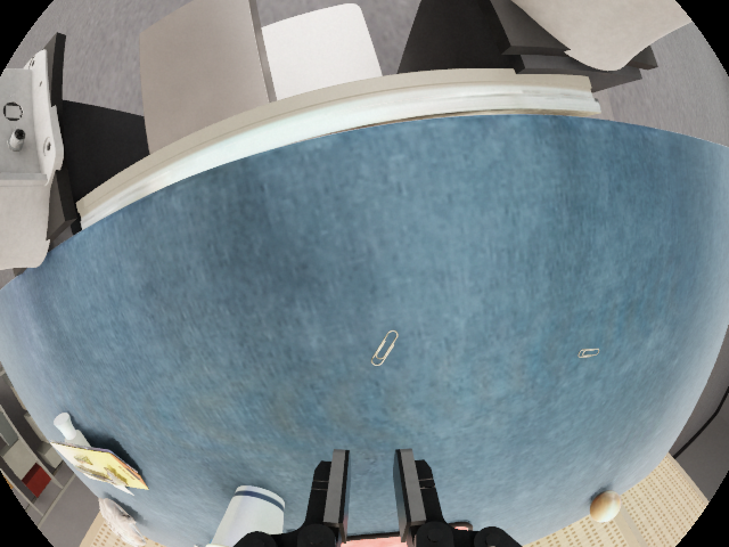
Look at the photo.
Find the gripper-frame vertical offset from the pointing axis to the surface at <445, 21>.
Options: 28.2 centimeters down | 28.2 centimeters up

28.2 centimeters up

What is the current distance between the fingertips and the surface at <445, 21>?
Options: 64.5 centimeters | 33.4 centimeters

33.4 centimeters

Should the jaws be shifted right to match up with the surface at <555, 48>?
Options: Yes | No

Yes

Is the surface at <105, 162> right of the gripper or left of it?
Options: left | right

left

